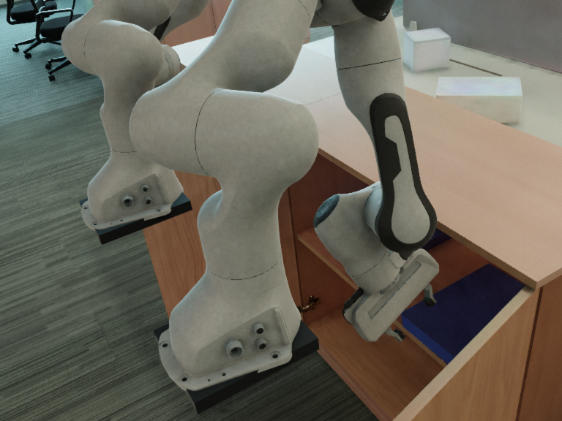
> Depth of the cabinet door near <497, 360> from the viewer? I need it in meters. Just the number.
0.93
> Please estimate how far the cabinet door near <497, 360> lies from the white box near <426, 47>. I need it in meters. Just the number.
1.47
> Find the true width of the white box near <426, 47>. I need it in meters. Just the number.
0.18
